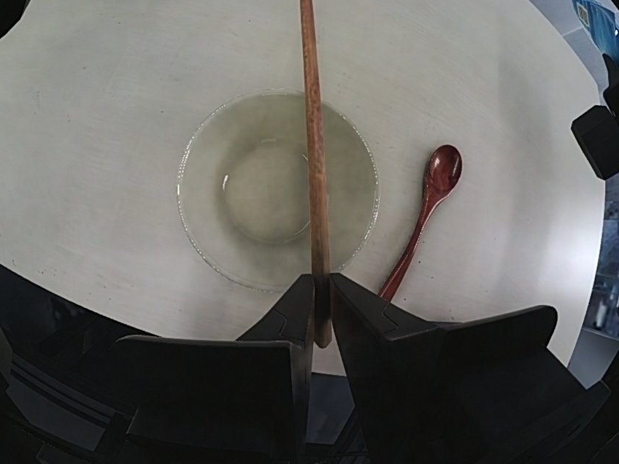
The camera is separated from the brown wooden utensil at (320,323) by 4 inches.
The point at (122,157) lies at a distance from the point at (533,109) of about 20 inches.
Taking depth into account, the brown wooden utensil at (320,323) and the point at (118,113) are 9 inches apart.
Comparing the dark red utensil at (439,174) with the point at (122,157), the object at greater depth is the dark red utensil at (439,174).
